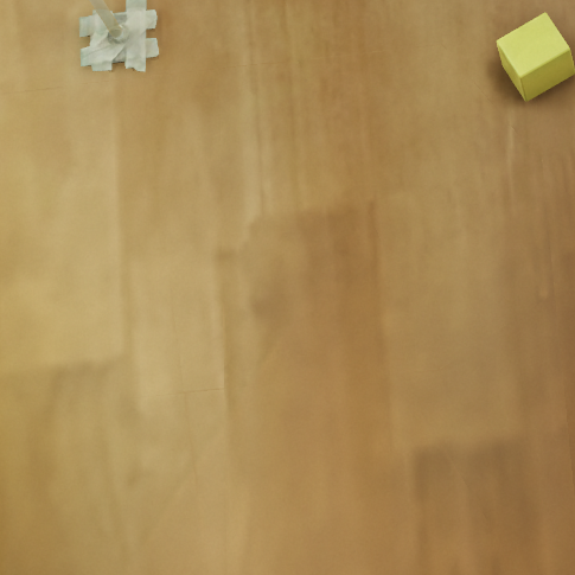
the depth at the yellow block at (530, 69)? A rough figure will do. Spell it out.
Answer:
one hundred twenty-five centimetres
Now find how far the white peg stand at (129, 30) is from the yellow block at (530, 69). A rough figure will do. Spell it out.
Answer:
twenty-five centimetres
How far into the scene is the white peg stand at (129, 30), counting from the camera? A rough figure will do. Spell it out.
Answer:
one hundred thirty-three centimetres
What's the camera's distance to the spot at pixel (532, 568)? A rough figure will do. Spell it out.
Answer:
one hundred nineteen centimetres
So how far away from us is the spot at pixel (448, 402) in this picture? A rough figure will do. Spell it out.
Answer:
one hundred twenty-three centimetres
